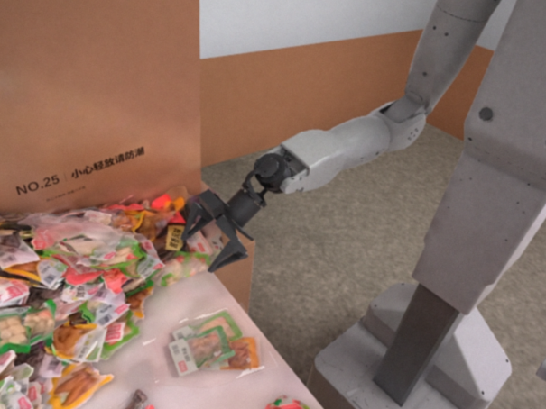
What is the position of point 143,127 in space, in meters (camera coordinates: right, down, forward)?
(-0.338, -0.201, 1.059)

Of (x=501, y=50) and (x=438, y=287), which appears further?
(x=438, y=287)

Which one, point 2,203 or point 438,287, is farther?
point 438,287

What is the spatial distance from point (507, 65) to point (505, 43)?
1.39 inches

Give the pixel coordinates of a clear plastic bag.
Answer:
(215, 365)

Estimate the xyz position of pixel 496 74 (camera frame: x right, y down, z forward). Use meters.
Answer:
(0.389, -0.227, 0.718)

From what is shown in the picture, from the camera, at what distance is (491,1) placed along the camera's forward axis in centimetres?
79.6

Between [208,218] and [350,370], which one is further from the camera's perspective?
[350,370]

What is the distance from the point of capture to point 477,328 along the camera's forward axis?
1388 millimetres

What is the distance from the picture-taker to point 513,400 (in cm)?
167.1

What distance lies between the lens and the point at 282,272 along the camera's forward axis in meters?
2.101

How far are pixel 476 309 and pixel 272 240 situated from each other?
113.3cm

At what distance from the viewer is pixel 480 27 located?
0.843 metres

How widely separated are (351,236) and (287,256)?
0.432 metres

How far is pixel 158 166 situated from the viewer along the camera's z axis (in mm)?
1155

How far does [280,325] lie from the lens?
184.1 cm

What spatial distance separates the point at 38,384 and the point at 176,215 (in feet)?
1.801

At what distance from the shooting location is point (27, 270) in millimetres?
835
